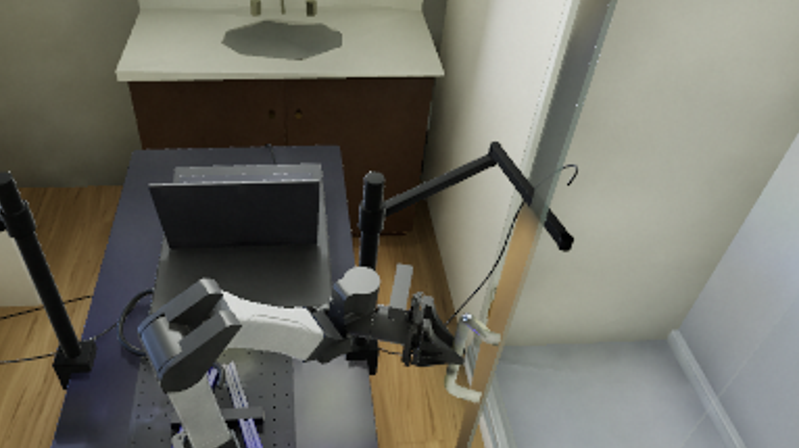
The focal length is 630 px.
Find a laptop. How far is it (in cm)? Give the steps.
Position in the image: (236, 215)
Edge pixels: (156, 213), (318, 207)
Apparent span = √((318 − 156)² + (213 − 207)²) = 162 px
Actual span ≈ 32.9 cm
Depth = focal length × actual span ÷ apparent span = 630 × 32.9 ÷ 162 = 127.9 cm
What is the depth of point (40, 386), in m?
2.081
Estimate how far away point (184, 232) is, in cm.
135.7
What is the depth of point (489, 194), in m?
1.937
